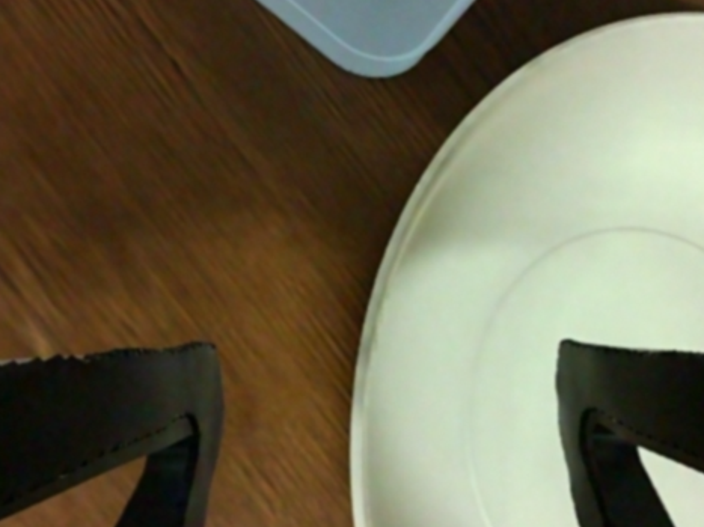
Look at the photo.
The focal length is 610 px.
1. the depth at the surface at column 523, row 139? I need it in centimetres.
16.2
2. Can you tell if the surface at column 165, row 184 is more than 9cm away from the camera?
yes
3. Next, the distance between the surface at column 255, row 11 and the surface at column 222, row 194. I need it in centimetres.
5.4
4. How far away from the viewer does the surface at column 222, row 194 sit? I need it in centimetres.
15.8
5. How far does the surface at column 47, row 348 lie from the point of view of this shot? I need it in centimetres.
14.2
